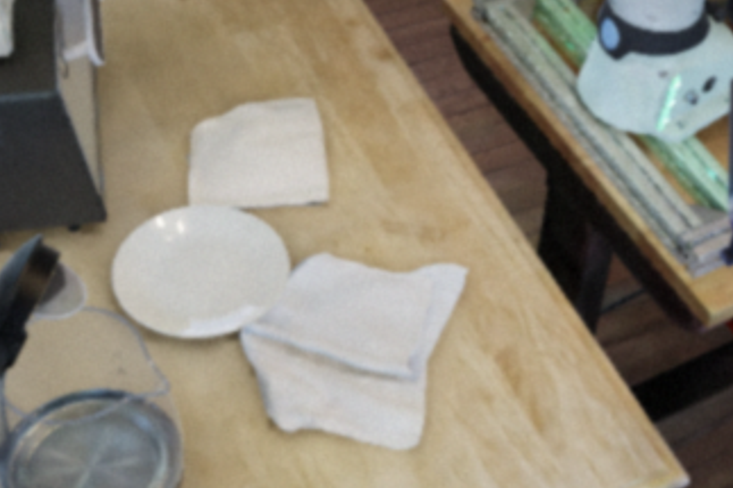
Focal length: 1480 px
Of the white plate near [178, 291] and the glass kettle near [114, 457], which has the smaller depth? the glass kettle
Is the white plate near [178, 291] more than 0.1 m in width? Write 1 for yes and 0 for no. 1
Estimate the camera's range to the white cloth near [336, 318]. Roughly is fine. 1.5 m
